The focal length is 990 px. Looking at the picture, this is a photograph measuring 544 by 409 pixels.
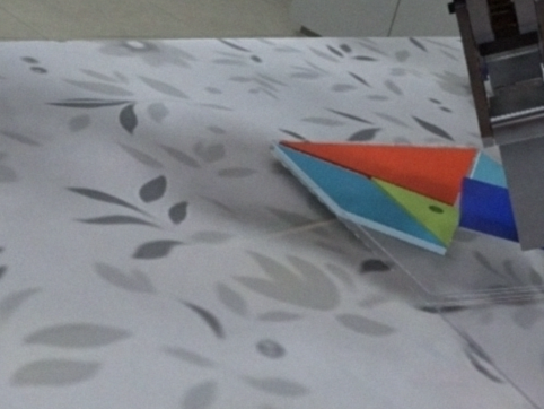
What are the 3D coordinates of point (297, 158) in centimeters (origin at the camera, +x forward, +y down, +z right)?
(49.0, -2.2, 1.3)

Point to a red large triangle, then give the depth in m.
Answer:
[406, 166], 0.519 m

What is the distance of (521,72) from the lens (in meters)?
0.437

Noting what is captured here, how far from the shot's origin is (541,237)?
1.328 ft

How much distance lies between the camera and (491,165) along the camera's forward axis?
55.6 centimetres

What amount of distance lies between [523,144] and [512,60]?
64 mm

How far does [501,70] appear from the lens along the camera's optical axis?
0.439 meters

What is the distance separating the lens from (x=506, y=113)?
36.5cm

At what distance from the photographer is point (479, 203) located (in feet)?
1.422

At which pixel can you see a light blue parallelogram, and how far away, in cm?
[325,174], 48.1 cm

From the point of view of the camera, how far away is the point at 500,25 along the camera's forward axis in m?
0.379

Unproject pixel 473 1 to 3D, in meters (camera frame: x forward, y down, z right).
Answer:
(0.360, -0.073, 0.073)

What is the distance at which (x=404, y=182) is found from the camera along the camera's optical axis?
49.8 cm
